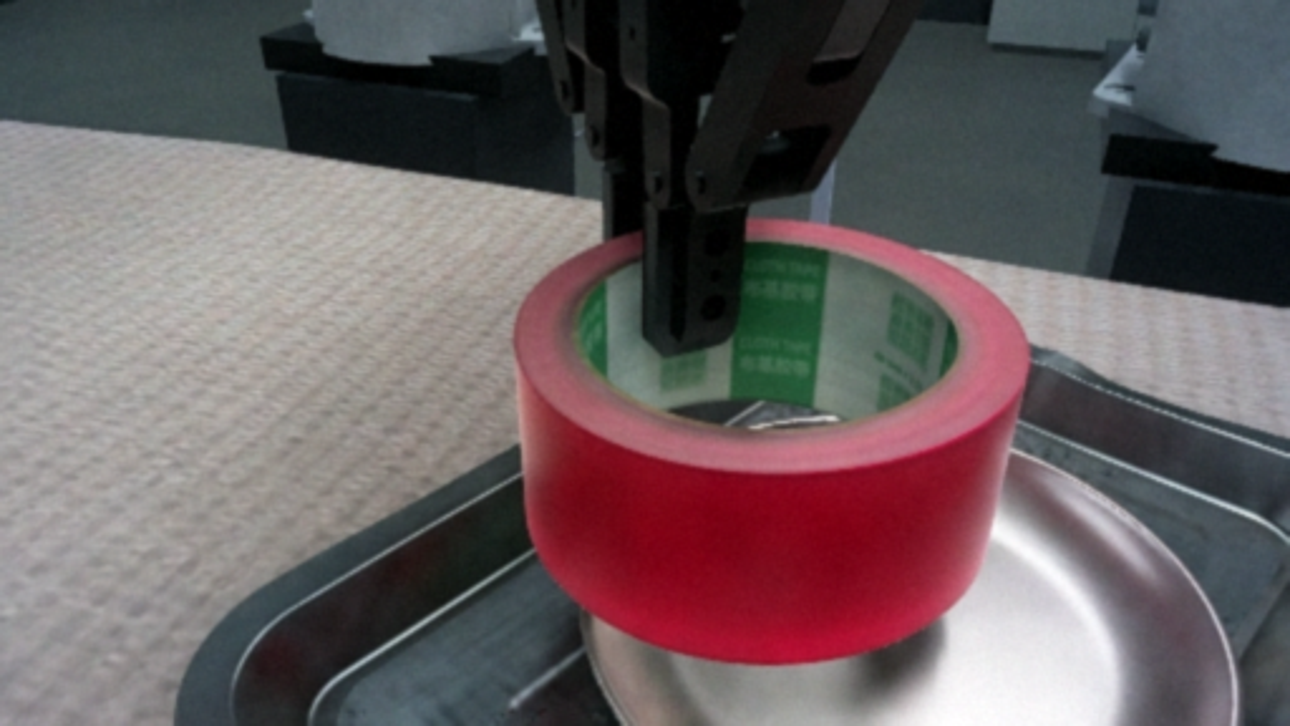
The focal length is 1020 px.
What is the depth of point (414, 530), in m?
0.241
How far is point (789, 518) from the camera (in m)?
0.166
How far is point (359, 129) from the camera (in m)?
0.635
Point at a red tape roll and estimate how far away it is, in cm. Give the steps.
Position in the image: (915, 515)
Edges: (522, 442), (1012, 442)
Span in the image = 1012 − 522 = 490 px
Physical span ≈ 8.8 cm
Distance from the camera = focal length × physical span / span in the image = 1020 × 8.8 / 490 = 18.3 cm
